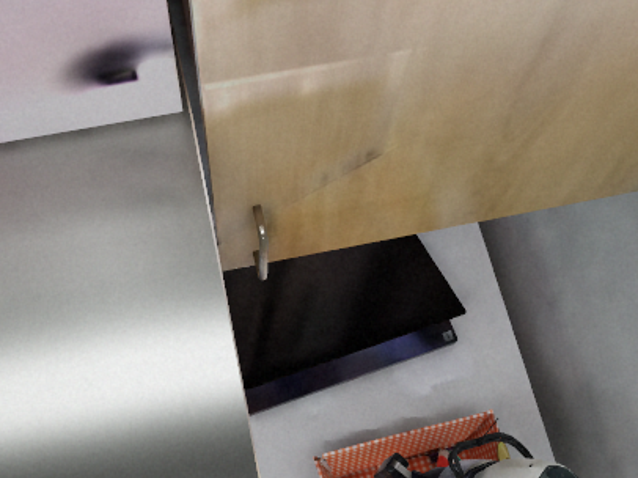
Question: Is the camera more than 5 ft away from the point at (385,109)? Return a boolean.
Answer: False

Question: Identify the one closer to the camera: the point at (65,161) or the point at (352,341).
Answer: point at (65,161)

Question: What distance is there between the point at (65,161) and the point at (145,209), in feet? Just the number.
Answer: 0.2

Question: Okay, the point at (374,425) versus the point at (145,209): which one's closer to the camera?
Answer: point at (145,209)

Question: I need to know: is the point at (296,422) over 3 ft from the camera? Return a boolean.
Answer: True

